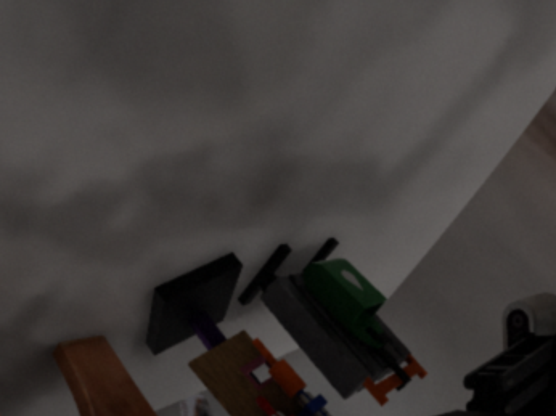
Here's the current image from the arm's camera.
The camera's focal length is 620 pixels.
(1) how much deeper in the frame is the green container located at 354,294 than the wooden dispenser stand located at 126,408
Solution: 12.0cm
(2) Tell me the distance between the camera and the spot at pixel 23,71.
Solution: 22.9cm
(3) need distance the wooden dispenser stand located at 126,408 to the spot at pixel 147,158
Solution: 17.7cm
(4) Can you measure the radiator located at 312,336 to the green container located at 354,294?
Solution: 4.9cm
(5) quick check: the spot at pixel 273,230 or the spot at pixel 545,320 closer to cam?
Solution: the spot at pixel 545,320
